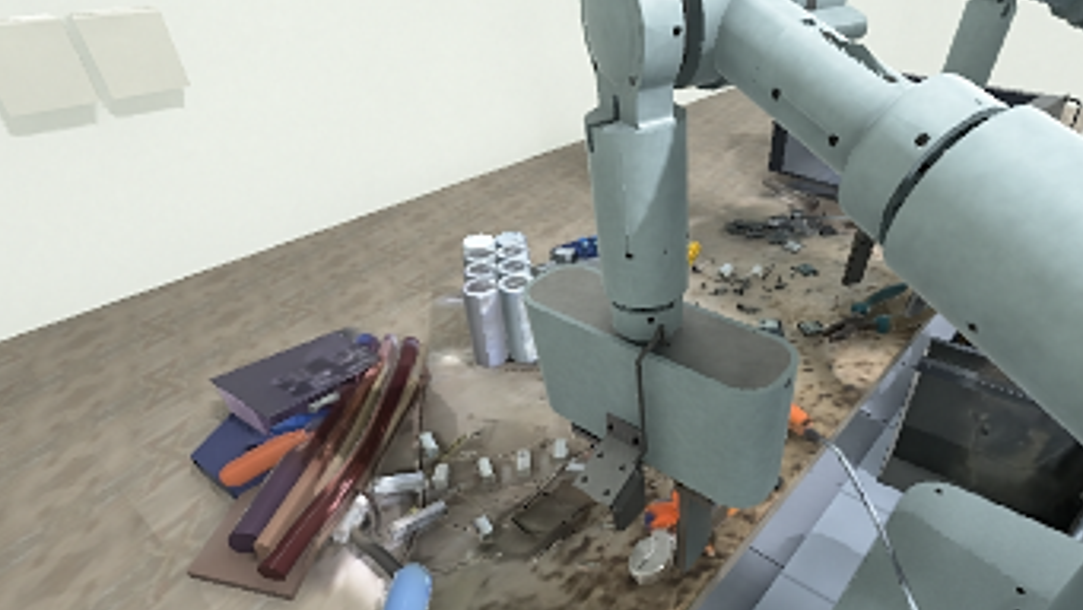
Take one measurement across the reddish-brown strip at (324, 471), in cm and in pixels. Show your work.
True span ≈ 7.1 cm
Opposite edges: (289, 448), (358, 494)
Span in the image = √((358 − 289)² + (494 − 448)²) = 83 px
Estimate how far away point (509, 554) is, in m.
0.462
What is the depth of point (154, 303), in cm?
75.8
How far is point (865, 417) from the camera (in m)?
1.750
